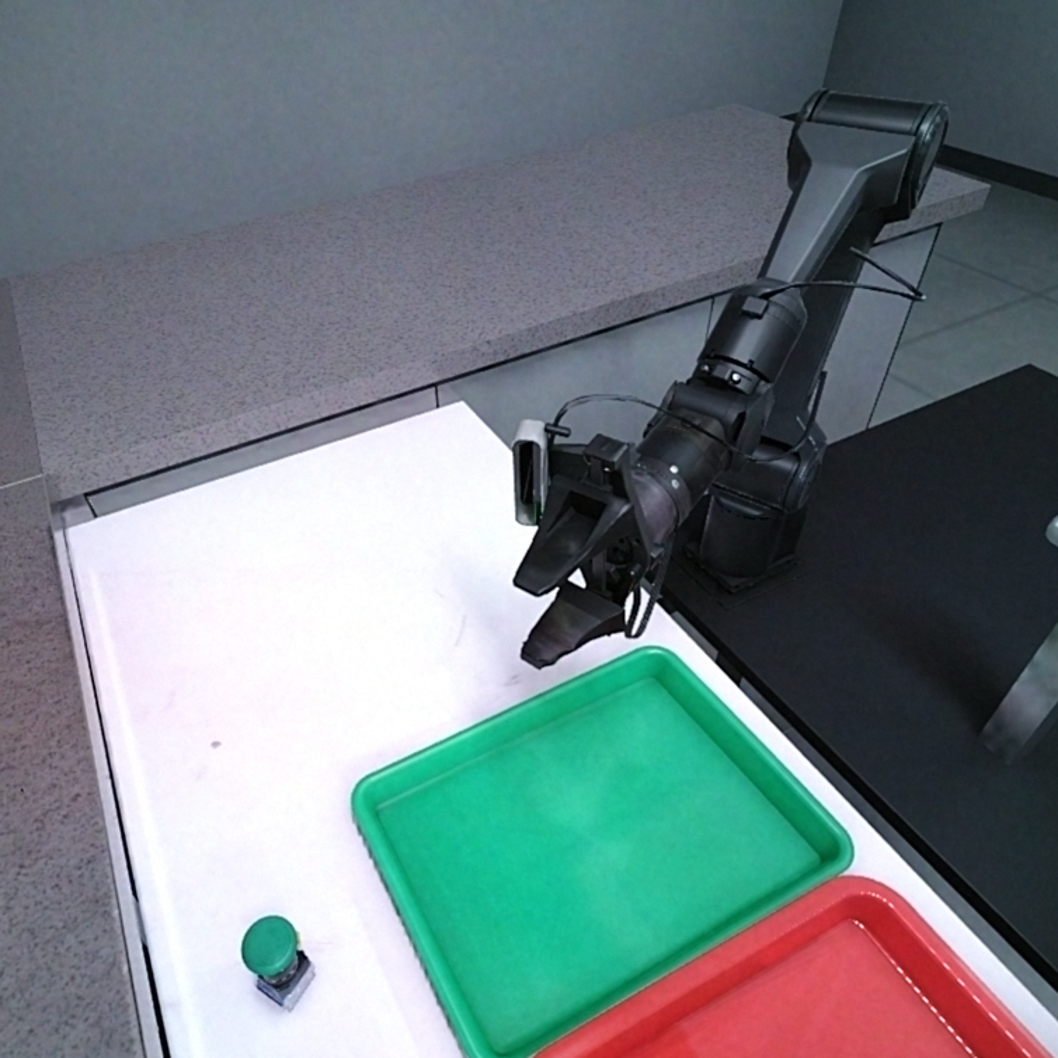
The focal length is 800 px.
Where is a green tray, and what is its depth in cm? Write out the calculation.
Pixel: (538, 822)
Edge pixels: (414, 942), (753, 731)
Apparent span = √((753 − 414)² + (942 − 731)²) = 399 px
Physical span ≈ 32.8 cm
Depth = focal length × physical span ÷ apparent span = 800 × 32.8 ÷ 399 = 65.8 cm
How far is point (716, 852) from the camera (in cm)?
63.1
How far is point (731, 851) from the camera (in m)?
0.631
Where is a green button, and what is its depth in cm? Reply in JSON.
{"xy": [277, 939], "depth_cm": 53.2}
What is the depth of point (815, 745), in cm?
71.0
